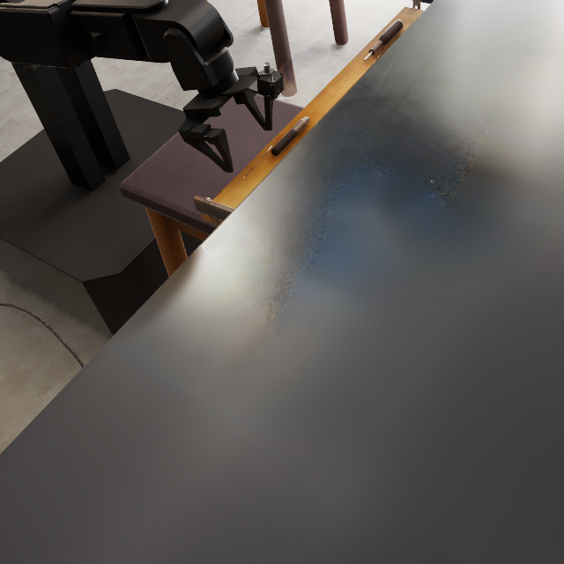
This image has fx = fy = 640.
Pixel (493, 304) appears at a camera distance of 0.58 meters.
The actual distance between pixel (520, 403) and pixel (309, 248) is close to 0.25 meters.
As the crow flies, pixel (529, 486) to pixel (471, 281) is 0.20 meters.
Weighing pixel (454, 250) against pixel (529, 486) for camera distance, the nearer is pixel (529, 486).
